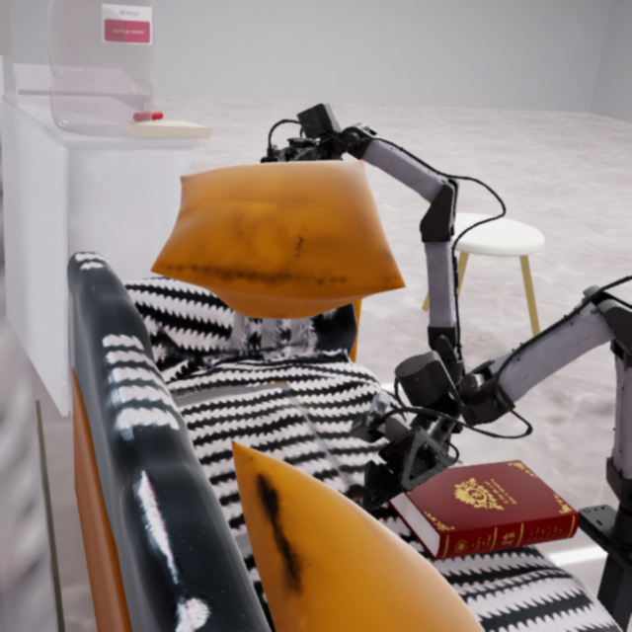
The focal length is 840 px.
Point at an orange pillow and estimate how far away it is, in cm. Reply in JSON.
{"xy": [268, 214], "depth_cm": 136.5}
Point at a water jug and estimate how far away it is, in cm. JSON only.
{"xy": [102, 49], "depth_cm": 207.2}
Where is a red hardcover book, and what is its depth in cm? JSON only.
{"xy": [438, 515], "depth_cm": 134.9}
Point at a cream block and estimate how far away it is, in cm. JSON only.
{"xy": [151, 130], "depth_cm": 220.5}
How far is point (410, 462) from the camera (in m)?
1.16
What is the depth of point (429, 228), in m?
1.77
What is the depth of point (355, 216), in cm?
139.7
